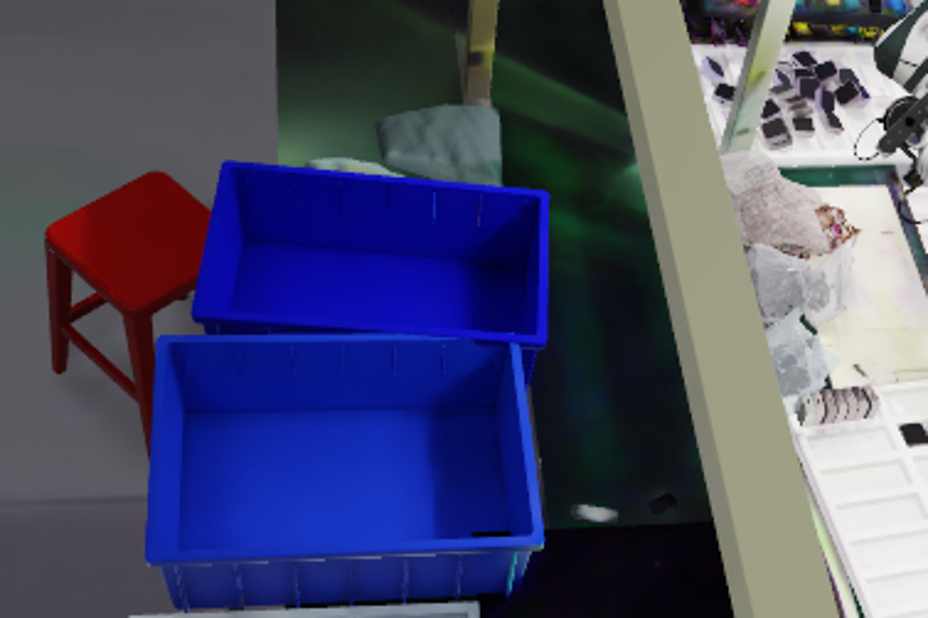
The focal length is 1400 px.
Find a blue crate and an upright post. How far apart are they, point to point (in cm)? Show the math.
Blue crate: at (281, 249), depth ≈ 232.2 cm
Upright post: at (779, 1), depth ≈ 226.8 cm
Gap in the image plane ≈ 91.3 cm
Depth gap = 232.2 - 226.8 = 5.4 cm
Distance = √(gap in the image plane² + depth gap²) = √(91.3² + 5.4²) = 91.5 cm
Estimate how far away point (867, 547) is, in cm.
217.9
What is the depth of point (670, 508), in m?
2.16
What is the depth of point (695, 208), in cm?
113.9
